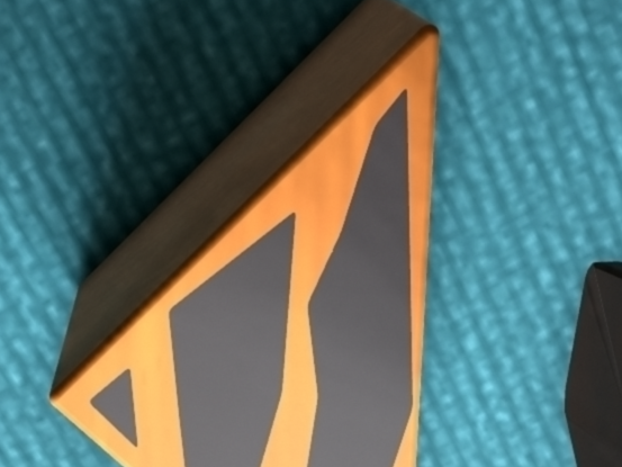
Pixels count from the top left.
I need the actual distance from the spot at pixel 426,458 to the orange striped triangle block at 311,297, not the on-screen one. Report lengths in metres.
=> roughly 0.042 m
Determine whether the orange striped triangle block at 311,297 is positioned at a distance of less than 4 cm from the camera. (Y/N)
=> N.
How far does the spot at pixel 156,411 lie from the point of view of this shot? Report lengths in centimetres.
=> I'd say 9.4 cm.
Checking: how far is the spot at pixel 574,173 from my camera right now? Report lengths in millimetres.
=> Looks like 120 mm.
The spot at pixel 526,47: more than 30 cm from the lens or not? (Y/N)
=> N.
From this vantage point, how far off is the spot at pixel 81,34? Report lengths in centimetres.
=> The depth is 11.2 cm.
